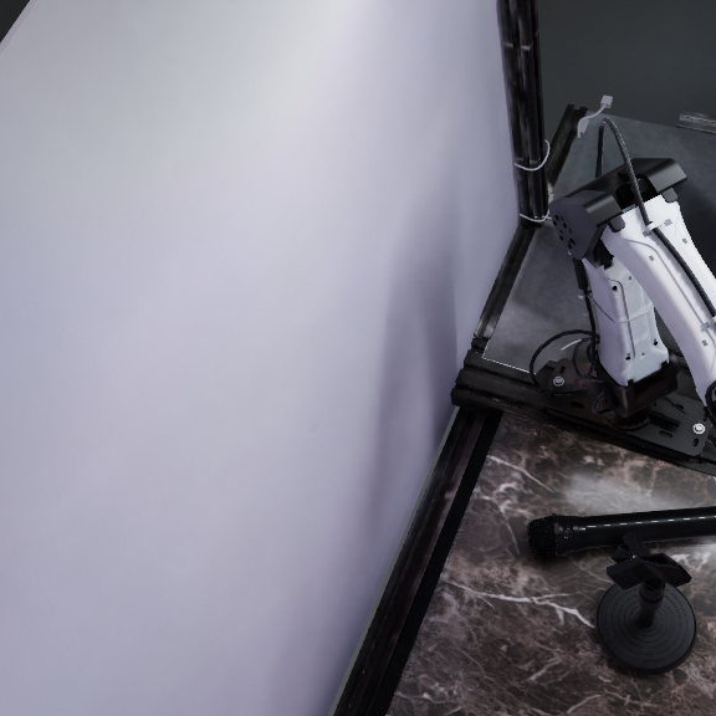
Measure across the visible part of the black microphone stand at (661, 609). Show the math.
Physical size ≈ 10.3 cm
Edges: (603, 594), (695, 618)
Apparent size = √((695 - 603)² + (618 - 594)²) = 95 px
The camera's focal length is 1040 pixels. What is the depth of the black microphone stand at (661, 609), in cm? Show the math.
Depth = focal length · physical size / apparent size = 1040 · 10.3 / 95 = 112.8 cm
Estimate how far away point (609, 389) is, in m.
1.175
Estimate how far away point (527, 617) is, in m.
1.225
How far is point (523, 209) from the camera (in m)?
1.432
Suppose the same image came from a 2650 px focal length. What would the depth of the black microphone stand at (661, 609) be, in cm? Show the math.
Depth = focal length · physical size / apparent size = 2650 · 10.3 / 95 = 287.3 cm
